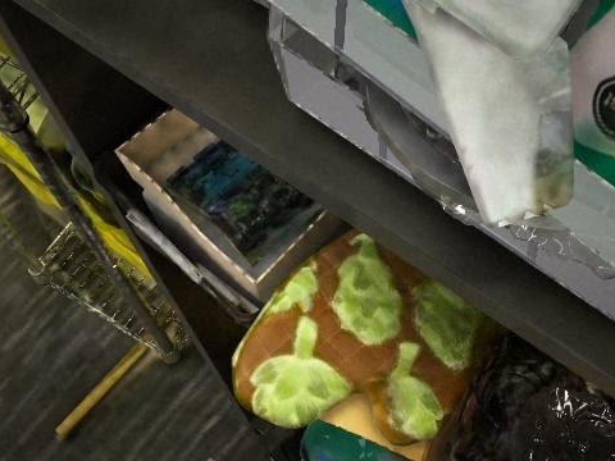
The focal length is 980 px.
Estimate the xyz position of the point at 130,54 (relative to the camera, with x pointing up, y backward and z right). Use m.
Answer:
(0.118, -0.653, -0.118)

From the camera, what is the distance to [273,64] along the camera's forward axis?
0.63m

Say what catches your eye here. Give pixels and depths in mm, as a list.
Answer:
- wooden stick (108, 383): 1741 mm

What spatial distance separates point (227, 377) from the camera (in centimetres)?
145.5

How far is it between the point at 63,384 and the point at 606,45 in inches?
61.17

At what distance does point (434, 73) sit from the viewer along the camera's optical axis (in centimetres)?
38.9

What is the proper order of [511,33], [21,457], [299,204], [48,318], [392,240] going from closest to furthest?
[511,33] → [392,240] → [299,204] → [21,457] → [48,318]

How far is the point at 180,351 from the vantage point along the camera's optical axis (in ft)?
5.72

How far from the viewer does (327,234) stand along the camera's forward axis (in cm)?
89.6

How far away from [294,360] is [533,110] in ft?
1.44

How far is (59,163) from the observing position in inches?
59.74

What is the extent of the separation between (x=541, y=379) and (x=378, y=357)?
143mm

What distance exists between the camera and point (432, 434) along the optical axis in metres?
0.76

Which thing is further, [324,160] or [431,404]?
[431,404]

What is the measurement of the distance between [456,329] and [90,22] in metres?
0.37

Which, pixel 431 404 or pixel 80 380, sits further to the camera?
pixel 80 380

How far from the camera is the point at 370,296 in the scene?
78.6 cm

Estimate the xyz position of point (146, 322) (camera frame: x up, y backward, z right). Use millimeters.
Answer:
(-149, -1592, -262)
